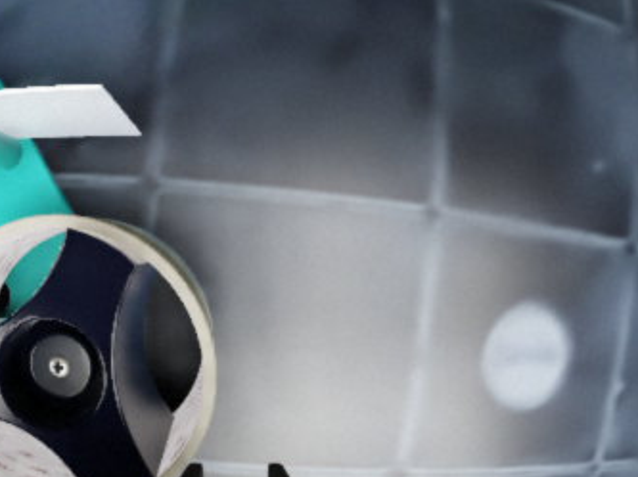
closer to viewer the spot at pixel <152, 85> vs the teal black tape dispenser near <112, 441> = the teal black tape dispenser near <112, 441>
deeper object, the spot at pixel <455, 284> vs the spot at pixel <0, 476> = the spot at pixel <455, 284>
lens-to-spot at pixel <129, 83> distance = 7 inches
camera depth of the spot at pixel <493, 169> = 8 inches
